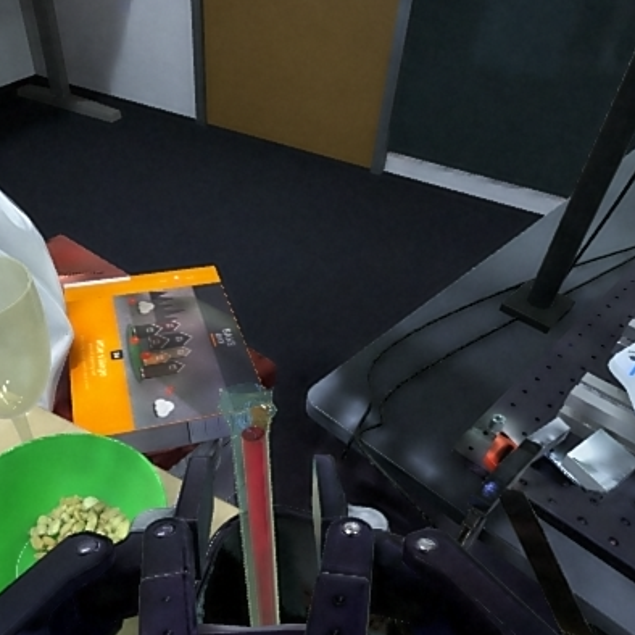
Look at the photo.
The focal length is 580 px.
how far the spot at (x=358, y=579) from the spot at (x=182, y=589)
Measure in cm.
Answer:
approx 3.8 cm
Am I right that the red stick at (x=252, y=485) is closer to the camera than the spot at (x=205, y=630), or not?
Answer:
no
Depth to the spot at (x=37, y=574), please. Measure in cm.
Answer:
It's about 12.3 cm away.
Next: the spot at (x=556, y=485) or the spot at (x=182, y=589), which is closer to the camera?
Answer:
The spot at (x=182, y=589).
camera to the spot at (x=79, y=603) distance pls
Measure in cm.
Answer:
13.3 cm.
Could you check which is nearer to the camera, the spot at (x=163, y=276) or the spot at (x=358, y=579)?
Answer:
The spot at (x=358, y=579), I think.
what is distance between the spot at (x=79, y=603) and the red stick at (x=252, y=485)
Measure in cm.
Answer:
14.7 cm
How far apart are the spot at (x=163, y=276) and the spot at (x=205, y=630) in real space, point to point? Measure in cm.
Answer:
I get 91.1 cm.
